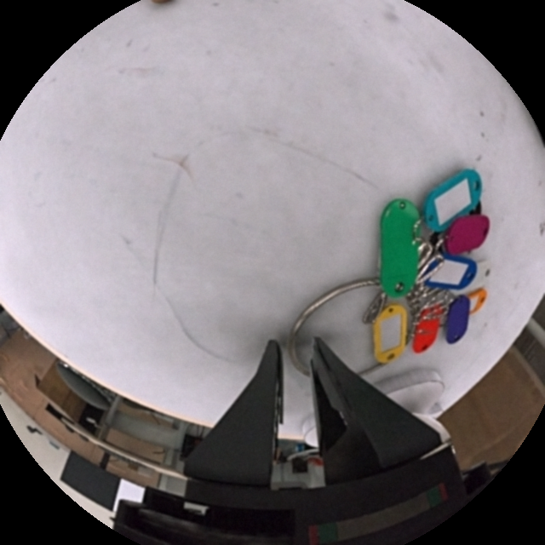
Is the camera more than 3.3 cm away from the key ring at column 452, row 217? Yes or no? Yes
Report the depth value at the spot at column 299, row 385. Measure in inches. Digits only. 5.4
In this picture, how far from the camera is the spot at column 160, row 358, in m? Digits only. 0.125
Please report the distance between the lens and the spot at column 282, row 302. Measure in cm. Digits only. 10.2
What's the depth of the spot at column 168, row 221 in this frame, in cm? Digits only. 8.2
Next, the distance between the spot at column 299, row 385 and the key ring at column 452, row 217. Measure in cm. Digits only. 14.5
